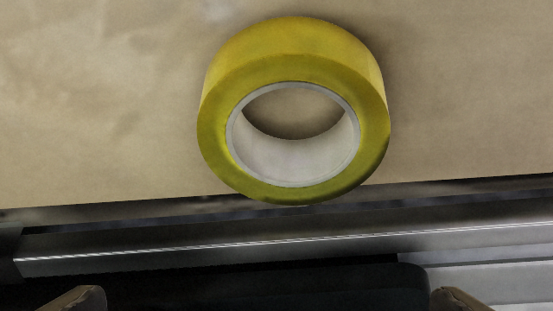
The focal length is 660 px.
Checking: how far is the yellow tape roll from my camera right now (millimeters)? Leave out the unit.
=> 147
How wide is the yellow tape roll, so I know how far to open the claw (millimeters)? Leave out the unit.
=> 45
